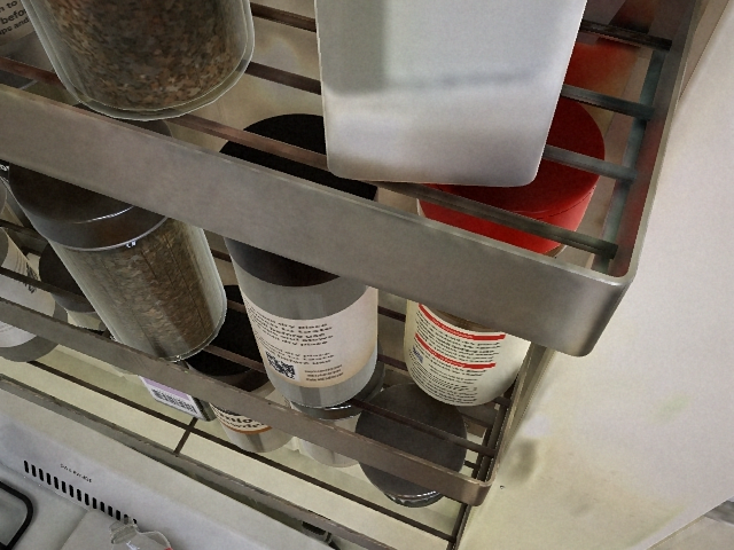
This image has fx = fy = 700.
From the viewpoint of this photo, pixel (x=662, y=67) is 0.16 metres away.
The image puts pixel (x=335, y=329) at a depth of 0.20 metres.
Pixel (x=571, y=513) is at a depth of 0.37 metres.
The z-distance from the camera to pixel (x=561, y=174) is 0.16 metres.
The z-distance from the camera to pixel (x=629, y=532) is 0.35 metres.
